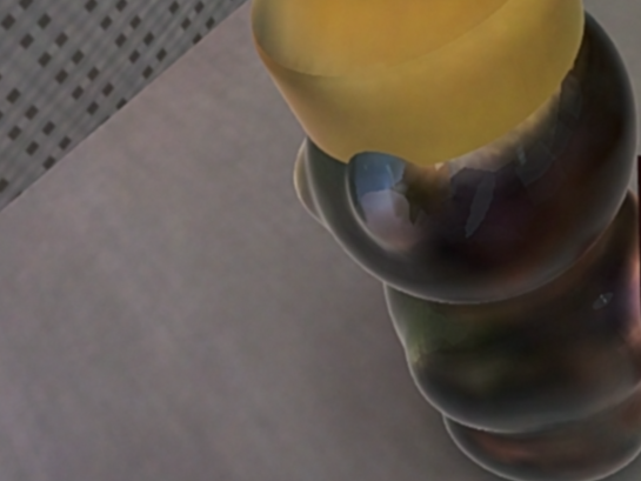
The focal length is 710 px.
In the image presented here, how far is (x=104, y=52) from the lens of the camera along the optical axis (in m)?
0.654

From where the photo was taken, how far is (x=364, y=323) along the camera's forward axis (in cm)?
22.7

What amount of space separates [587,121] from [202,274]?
0.198 m

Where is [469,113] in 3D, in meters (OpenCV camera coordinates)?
(0.017, -0.015, 0.082)

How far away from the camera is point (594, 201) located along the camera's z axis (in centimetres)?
9.4

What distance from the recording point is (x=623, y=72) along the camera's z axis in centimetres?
9.9

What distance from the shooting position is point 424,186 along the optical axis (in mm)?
89

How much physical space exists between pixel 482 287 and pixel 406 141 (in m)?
0.027

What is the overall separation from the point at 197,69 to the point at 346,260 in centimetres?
14.9

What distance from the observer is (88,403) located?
0.259 m

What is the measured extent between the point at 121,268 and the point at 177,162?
2.09 inches

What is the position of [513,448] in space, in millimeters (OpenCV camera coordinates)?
(44, 48, 155)

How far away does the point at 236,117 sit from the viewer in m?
0.315

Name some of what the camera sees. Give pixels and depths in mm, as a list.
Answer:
- honey bottle (552, 398): 128 mm

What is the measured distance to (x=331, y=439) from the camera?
20.9cm

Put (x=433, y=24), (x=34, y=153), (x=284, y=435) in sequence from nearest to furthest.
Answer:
(x=433, y=24) < (x=284, y=435) < (x=34, y=153)

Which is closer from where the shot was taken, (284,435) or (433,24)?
(433,24)

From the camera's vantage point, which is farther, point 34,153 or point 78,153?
point 34,153
